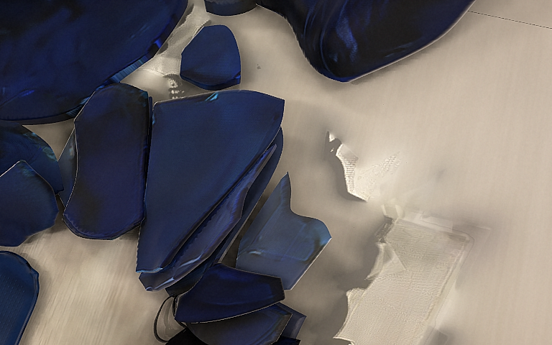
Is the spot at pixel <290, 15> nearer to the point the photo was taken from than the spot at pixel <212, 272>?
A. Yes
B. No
B.
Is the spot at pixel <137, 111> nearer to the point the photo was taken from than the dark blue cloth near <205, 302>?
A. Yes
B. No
B.
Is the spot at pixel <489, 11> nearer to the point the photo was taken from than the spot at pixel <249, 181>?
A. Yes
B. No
B.
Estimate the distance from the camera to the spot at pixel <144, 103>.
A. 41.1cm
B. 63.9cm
B.
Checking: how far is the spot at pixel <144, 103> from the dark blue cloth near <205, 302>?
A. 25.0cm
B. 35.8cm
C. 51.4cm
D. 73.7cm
A.
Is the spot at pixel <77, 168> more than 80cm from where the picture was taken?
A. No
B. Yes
A.
